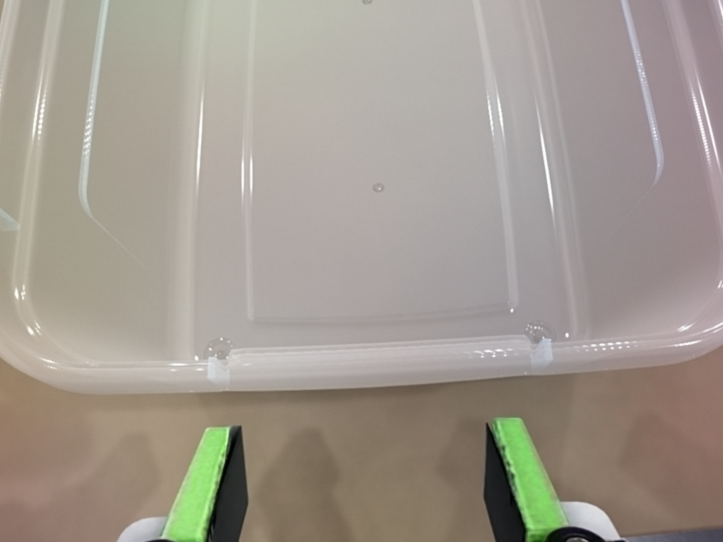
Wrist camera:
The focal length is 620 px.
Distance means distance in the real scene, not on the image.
* **the point at <90, 523> to the point at <308, 419> straight line:** 9.1 cm
* **the point at <126, 455> to the point at <106, 514> straight line:** 2.2 cm
* **the point at <169, 533> to the point at <670, 531> straight line:** 19.2 cm
* **depth at the point at <670, 531>:** 22.5 cm
* **nearest to cam (the point at <169, 533>|the point at <90, 523>):** The point at <169, 533>
* **the point at <665, 441> depth (from camera):** 23.6 cm
* **the point at <308, 419> camera distance:** 24.6 cm
* **the point at <106, 514> distance from lens:** 23.6 cm
